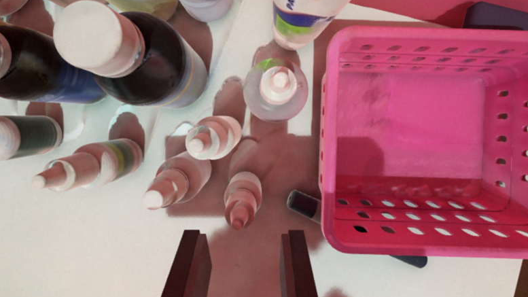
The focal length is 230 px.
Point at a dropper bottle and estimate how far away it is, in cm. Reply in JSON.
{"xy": [10, 145], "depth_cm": 14.6}
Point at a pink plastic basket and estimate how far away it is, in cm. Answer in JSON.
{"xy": [415, 151], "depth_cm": 18.2}
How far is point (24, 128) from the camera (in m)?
0.154
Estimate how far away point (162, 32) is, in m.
0.115
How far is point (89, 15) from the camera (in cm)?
8.8
